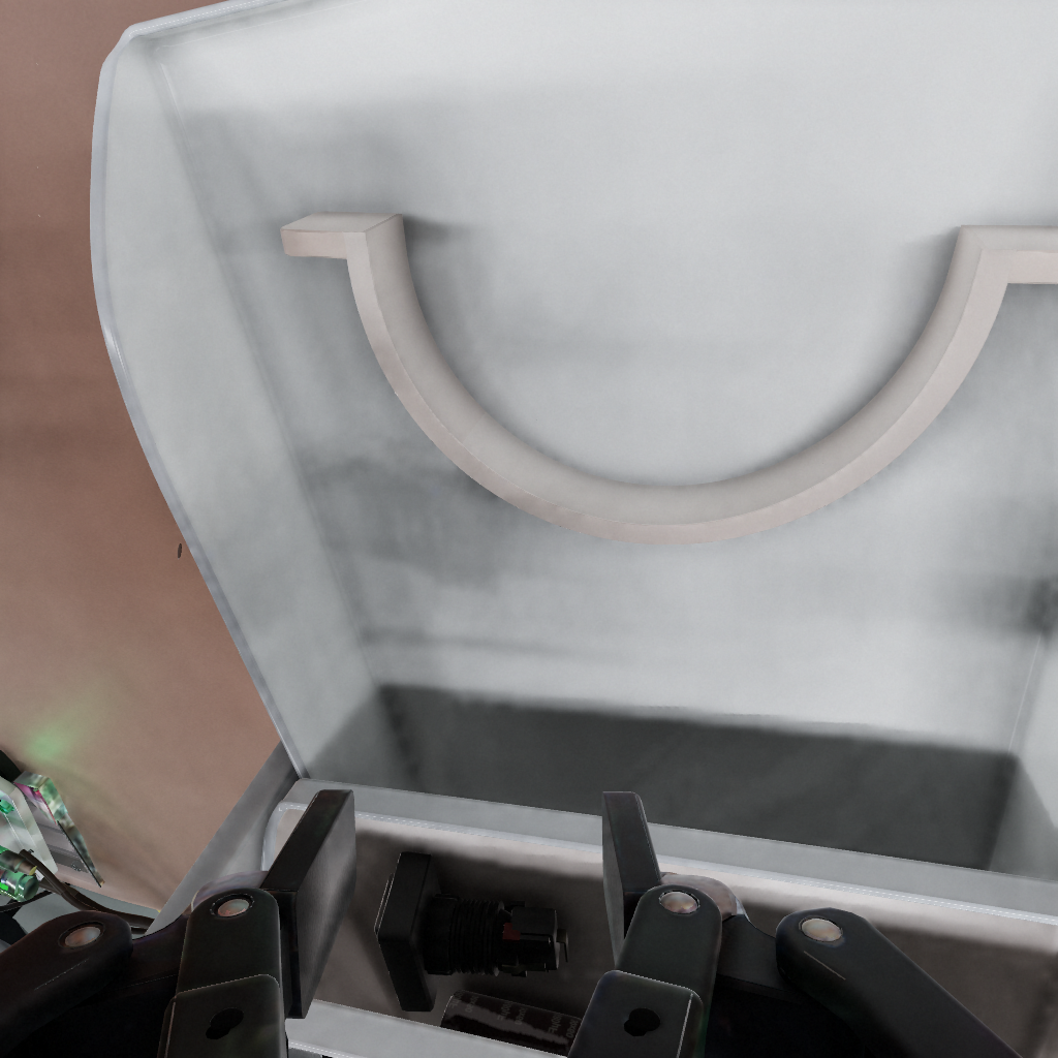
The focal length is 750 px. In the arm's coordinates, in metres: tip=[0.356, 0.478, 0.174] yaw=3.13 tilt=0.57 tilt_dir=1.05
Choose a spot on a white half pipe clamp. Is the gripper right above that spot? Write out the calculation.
White half pipe clamp: pixel (396, 305)
Spot straight below the gripper: (617, 518)
Offset right in the picture ~ -0.066 m
Offset up in the picture ~ 0.073 m
Picture right, in the arm's axes = (cos(yaw), sin(yaw)) = (cos(3.13), sin(3.13)) = (-1.000, 0.012)
Picture up, in the arm's axes = (-sin(yaw), cos(yaw)) = (-0.012, -1.000)
Move = offset right * picture right + offset up * picture up = -0.066 * (-1.000, 0.012) + 0.073 * (-0.012, -1.000) = (0.065, -0.074) m
New position = tip + move = (0.356, 0.478) + (0.065, -0.074) = (0.421, 0.404) m
Length of the move = sqrt(0.065**2 + (-0.074)**2) = 0.098 m
Lined up (within 0.02 m)? 0.098 >= 0.02, so no
